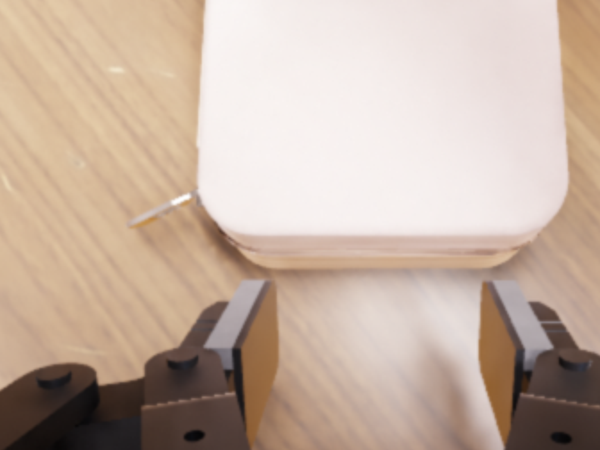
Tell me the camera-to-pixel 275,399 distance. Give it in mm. About 219 mm
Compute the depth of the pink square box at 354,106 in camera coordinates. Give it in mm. About 185 mm
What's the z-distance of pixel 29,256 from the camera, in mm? About 240 mm
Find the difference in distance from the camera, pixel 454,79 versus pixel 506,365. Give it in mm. About 61 mm
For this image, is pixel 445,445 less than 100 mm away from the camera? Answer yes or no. No
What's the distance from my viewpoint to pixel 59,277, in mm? About 237 mm
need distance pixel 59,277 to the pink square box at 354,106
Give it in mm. About 117 mm
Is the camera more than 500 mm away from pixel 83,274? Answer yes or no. No
